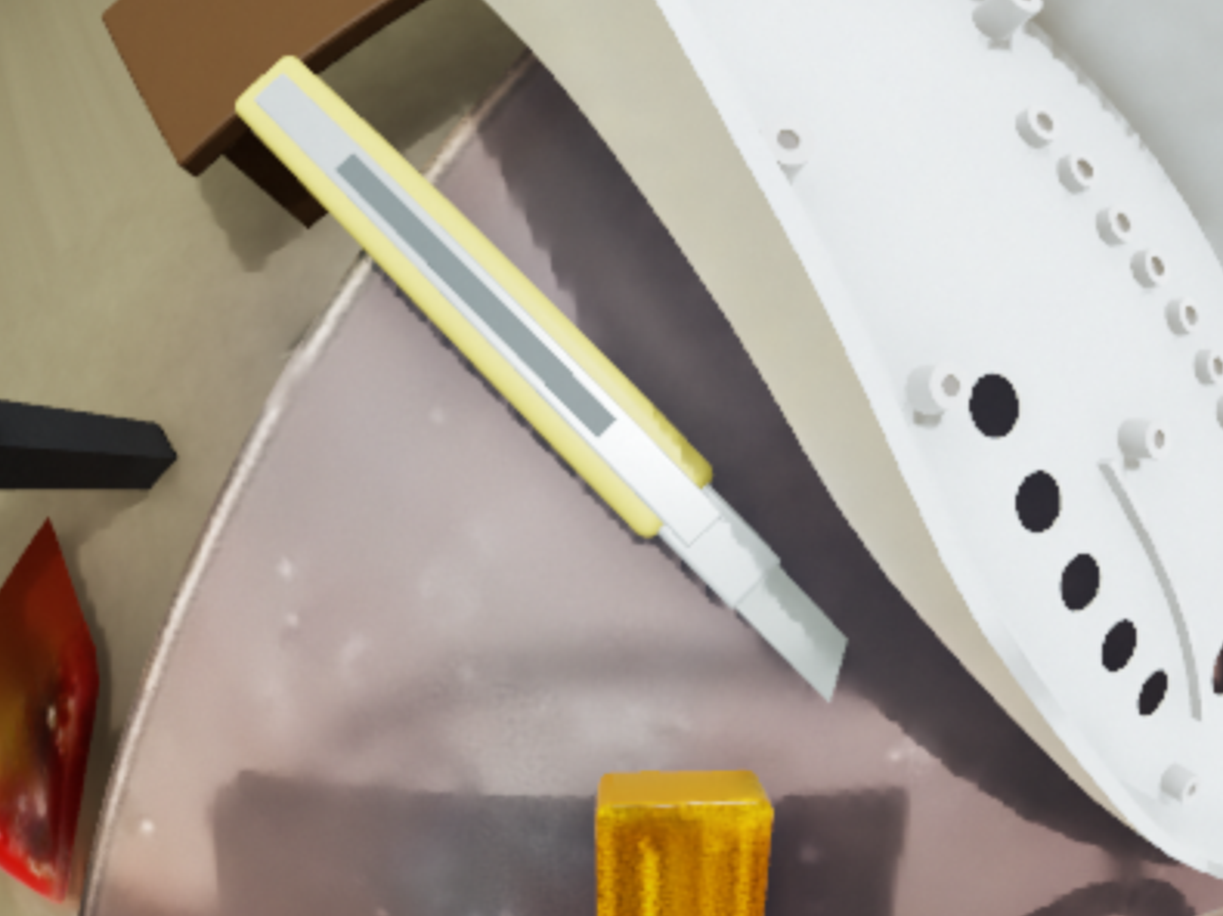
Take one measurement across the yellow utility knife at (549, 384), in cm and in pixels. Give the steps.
Real size ≈ 1.3 cm
Endpoints: (520, 413), (592, 343)
Size in the image = √((592 - 520)² + (413 - 343)²) = 100 px
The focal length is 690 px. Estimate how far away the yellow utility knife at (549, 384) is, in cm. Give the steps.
Distance = focal length × real size / size in the image = 690 × 1.3 / 100 = 9.0 cm
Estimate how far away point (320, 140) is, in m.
0.079
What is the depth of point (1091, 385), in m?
0.083
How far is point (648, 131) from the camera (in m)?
0.052
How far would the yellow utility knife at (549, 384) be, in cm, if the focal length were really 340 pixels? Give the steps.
Distance = focal length × real size / size in the image = 340 × 1.3 / 100 = 4.4 cm
